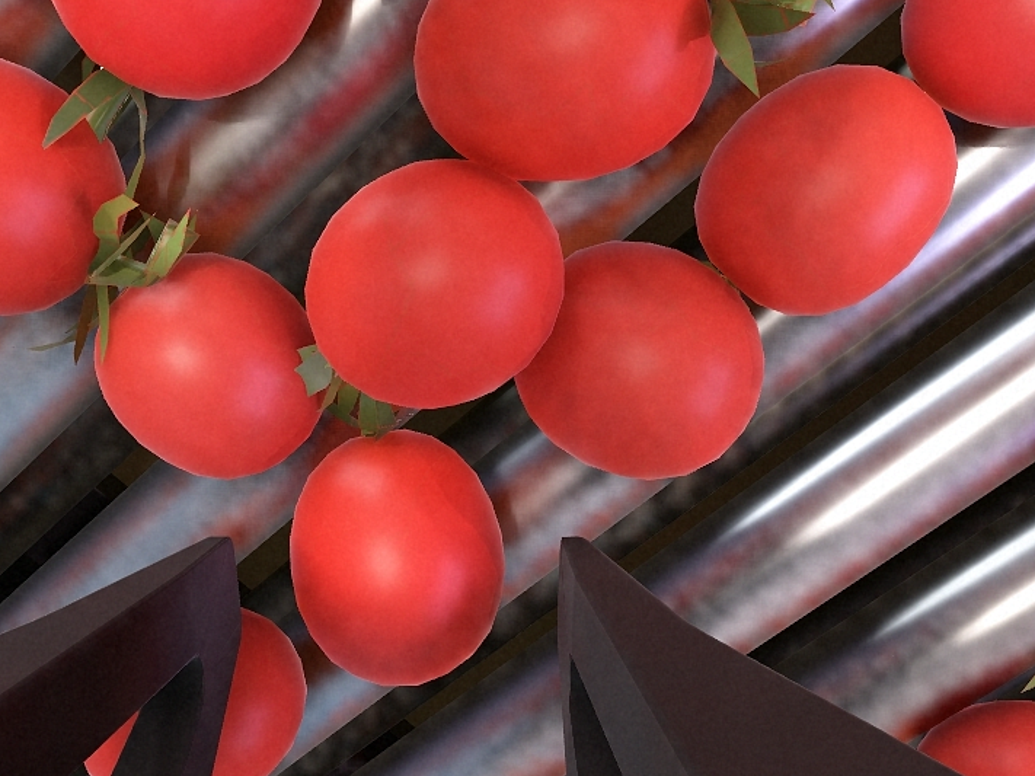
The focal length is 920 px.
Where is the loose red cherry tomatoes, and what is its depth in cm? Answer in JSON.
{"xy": [425, 251], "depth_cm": 8.7}
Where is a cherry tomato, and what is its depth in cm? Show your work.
Position in the image: (434, 548)
Edges: (359, 678), (433, 438)
Size in pixels = √((433 - 359)² + (678 - 438)²) = 251 px
Physical size ≈ 3.0 cm
Depth = focal length · physical size / size in pixels = 920 · 3.0 / 251 = 11.0 cm
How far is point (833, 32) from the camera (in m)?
0.10
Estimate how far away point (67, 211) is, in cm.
9.3
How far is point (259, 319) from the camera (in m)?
0.10
